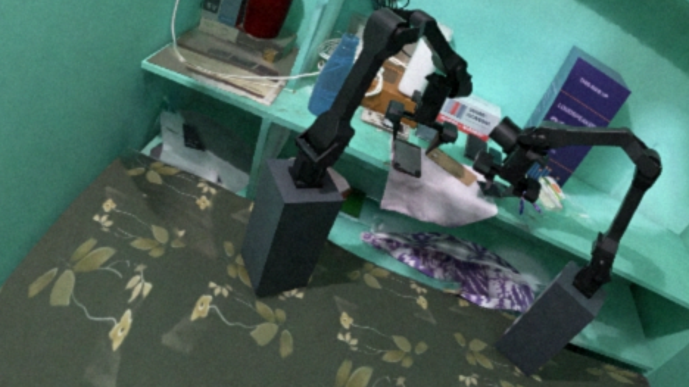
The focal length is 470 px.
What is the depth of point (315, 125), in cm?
93.8
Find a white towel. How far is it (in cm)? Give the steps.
Pixel: (440, 190)
Opposite edges: (388, 172), (495, 205)
Size in pixels = √((495 - 388)² + (205 - 172)²) = 112 px
Real size ≈ 30.6 cm
Distance from the camera = focal length × real size / size in pixels = 470 × 30.6 / 112 = 128.4 cm
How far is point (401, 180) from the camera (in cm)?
120.5
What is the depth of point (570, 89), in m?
1.289
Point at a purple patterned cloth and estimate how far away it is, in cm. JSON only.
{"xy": [436, 261], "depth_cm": 146.5}
